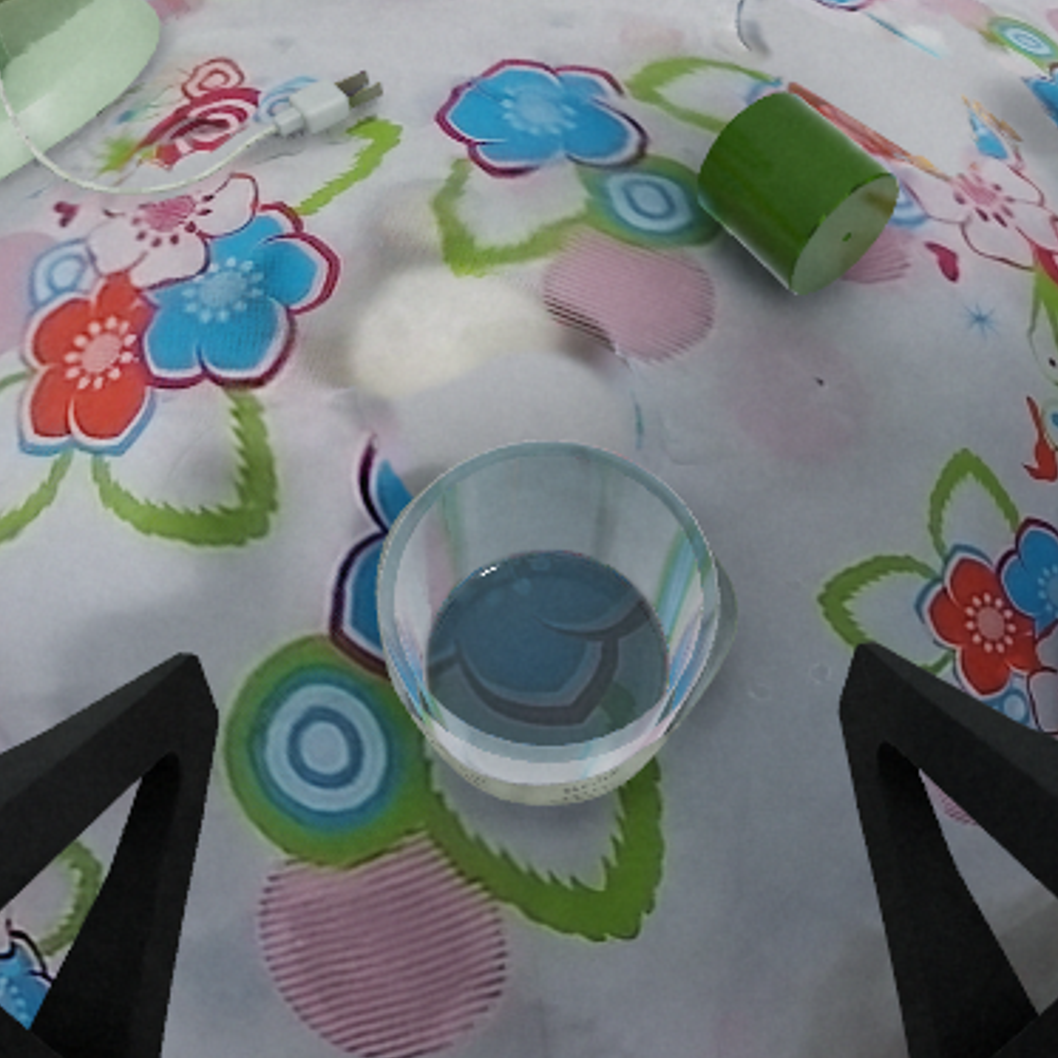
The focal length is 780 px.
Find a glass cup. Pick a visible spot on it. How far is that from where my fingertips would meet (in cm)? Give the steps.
Where the fingertips would meet: at (526, 695), depth ≈ 10.5 cm
Glass cup: at (574, 574), depth ≈ 19.6 cm
Forward = object depth - fingertip depth = 19.6 - 10.5 = 9.1 cm
Right of the fingertips ≈ 1.1 cm
Down from the fingertips ≈ 0.0 cm
Distance = sqrt(forward^2 + right^2 + down^2) = sqrt(9.1^2 + 1.1^2 + 0.0^2) = 9.2 cm
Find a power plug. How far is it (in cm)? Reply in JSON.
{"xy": [313, 112], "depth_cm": 28.6}
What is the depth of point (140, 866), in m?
0.08
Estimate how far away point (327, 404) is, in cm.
23.2
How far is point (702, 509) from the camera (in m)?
0.21
